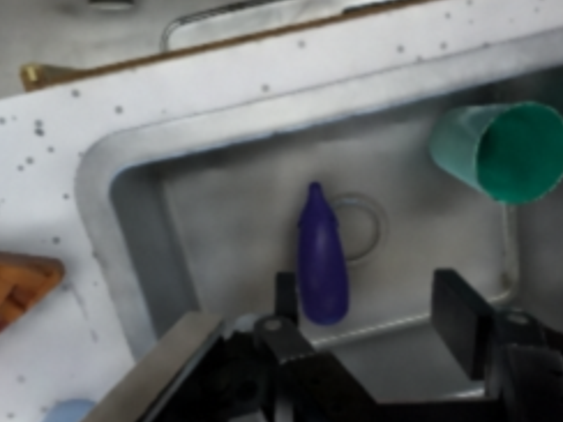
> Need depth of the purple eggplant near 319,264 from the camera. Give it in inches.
10.5 inches
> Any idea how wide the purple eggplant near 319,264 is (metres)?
0.026 metres
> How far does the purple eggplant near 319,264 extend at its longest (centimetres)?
7.6 centimetres
